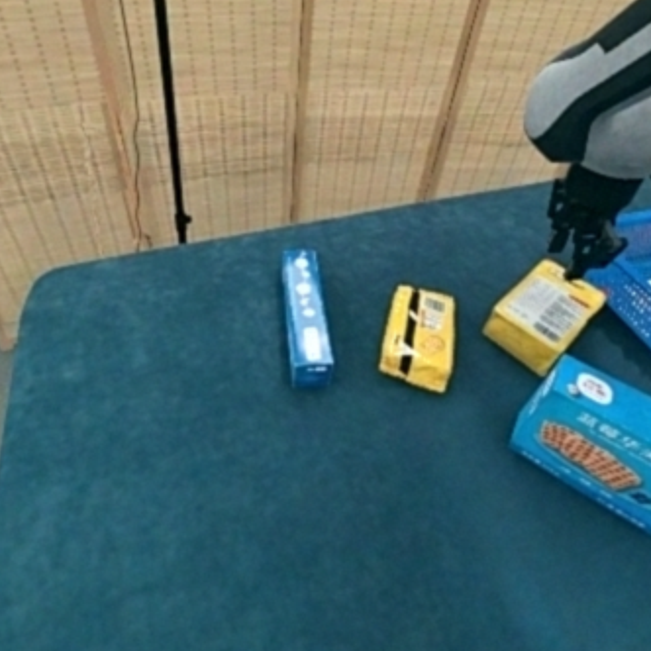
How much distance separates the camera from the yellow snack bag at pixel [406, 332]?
24.8 inches
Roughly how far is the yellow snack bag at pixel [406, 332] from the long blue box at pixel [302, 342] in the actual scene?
5.7 inches
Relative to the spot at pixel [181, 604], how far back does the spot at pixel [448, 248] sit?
13.1 inches
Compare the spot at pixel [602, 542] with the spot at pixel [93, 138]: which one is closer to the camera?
the spot at pixel [602, 542]
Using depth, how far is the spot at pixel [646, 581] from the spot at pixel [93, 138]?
52.8 inches
